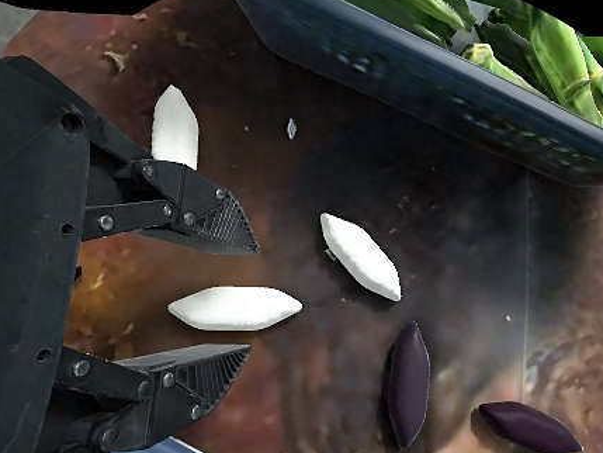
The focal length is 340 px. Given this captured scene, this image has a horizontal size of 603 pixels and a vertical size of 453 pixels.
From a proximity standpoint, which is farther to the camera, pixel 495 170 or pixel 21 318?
pixel 495 170

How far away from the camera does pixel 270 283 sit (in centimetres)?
23.0

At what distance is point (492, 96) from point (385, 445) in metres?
0.21

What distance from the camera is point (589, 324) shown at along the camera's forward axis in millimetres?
209

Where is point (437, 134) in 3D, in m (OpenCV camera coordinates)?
(0.109, -0.070, 0.248)

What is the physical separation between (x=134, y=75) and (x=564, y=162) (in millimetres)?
297

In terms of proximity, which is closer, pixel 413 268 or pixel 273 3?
pixel 273 3

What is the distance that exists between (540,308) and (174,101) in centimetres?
28.5

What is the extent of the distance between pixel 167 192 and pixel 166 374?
0.205 feet

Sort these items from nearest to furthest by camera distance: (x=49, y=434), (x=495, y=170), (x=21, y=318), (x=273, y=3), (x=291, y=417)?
(x=21, y=318) → (x=49, y=434) → (x=273, y=3) → (x=291, y=417) → (x=495, y=170)

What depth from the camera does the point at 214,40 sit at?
0.889ft

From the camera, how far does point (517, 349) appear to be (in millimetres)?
209

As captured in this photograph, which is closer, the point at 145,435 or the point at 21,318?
the point at 21,318

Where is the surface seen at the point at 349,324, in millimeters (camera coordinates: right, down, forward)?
(36, 65, 221)

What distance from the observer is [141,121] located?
259 millimetres

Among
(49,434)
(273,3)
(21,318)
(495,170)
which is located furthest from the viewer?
(495,170)

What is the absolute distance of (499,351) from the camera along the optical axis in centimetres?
21.0

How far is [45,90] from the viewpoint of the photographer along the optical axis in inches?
3.13

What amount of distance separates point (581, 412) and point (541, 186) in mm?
169

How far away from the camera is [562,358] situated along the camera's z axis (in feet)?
0.67

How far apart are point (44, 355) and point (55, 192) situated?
1.25 inches

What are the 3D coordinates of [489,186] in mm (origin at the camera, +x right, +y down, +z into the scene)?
(147, -31, 237)

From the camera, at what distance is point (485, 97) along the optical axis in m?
0.16
